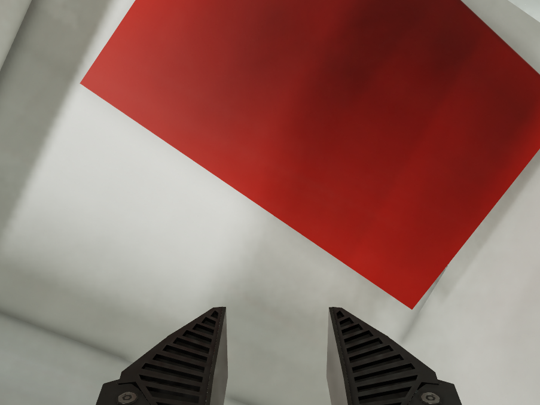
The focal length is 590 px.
Relative to the camera, is the point at (x=521, y=185) nearer than the point at (x=415, y=384)?

No

Using depth, how far is the point at (x=415, y=384) from the point at (x=377, y=273)?

Around 23.3 cm

What distance is the red rectangular block near (x=387, y=158) from the camera at?

Around 36.7 cm

Range to the point at (x=220, y=107)?

Around 34.1 cm

Give me the range from the camera to the point at (x=377, y=273).

Around 38.7 cm

